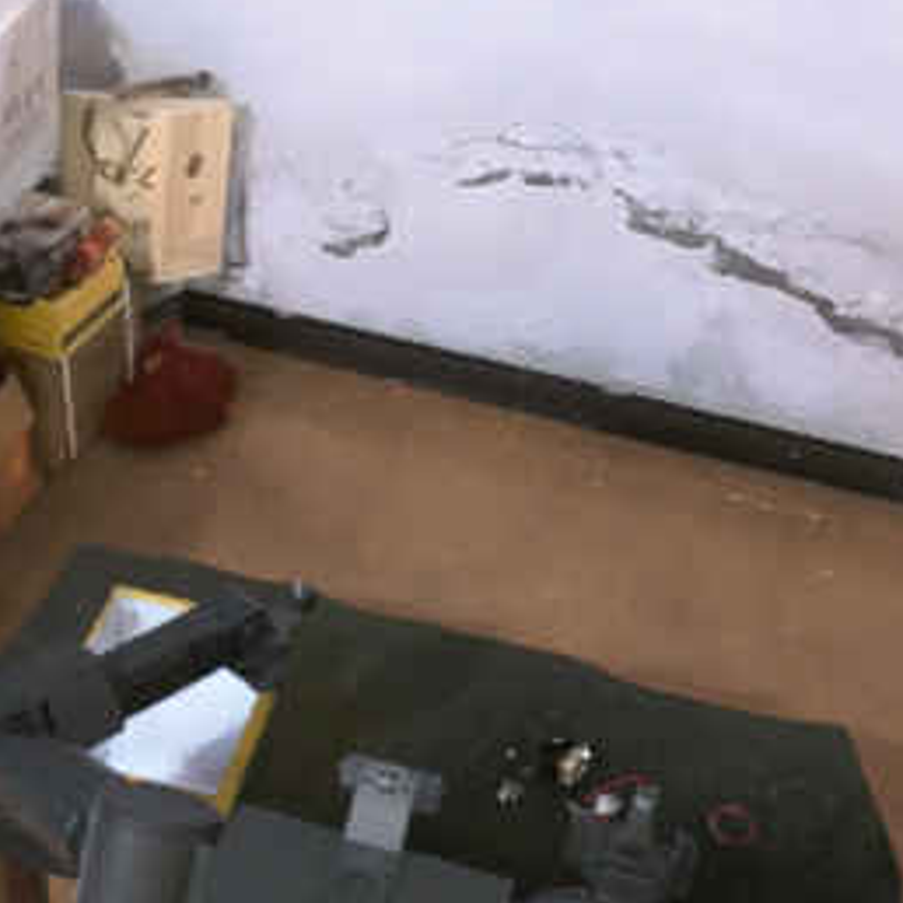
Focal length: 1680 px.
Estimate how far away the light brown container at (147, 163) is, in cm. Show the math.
Real size ≈ 37.6 cm
Endpoints: (147, 80), (147, 280)
Apparent size = 280 − 80 = 200 px
Depth = focal length × real size ÷ apparent size = 1680 × 37.6 ÷ 200 = 315.8 cm
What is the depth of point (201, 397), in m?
3.476
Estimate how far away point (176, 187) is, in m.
3.251
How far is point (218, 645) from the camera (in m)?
1.948
